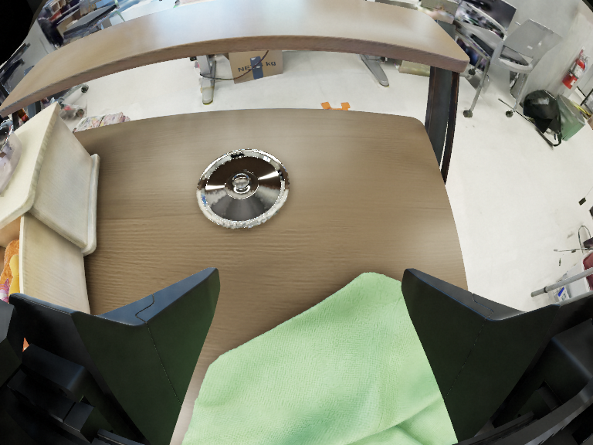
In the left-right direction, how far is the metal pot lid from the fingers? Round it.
left by 6 cm

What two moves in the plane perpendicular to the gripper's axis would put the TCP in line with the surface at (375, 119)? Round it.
right by 10 cm, then up by 9 cm

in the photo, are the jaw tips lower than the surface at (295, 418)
no

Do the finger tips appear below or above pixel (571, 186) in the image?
below

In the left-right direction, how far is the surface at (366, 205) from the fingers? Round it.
right by 6 cm

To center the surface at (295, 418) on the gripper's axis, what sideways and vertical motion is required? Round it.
left by 1 cm, then down by 14 cm

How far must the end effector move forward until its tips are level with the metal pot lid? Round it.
16 cm

